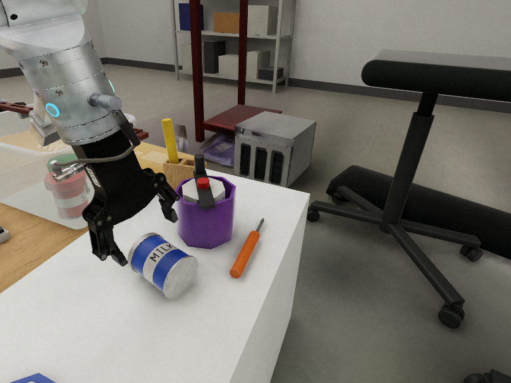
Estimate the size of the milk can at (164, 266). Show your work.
Physical span ≈ 8.7 cm
Edge pixels: (133, 245), (191, 284)
Span in the image = sqrt((191 - 133)^2 + (284 - 245)^2) = 70 px
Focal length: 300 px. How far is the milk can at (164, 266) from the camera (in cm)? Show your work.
Depth = focal length * physical span / span in the image = 300 * 8.7 / 70 = 37.3 cm
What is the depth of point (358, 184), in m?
1.28
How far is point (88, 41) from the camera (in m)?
0.23
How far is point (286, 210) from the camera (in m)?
0.53
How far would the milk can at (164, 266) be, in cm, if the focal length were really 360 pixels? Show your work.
Depth = focal length * physical span / span in the image = 360 * 8.7 / 70 = 44.7 cm
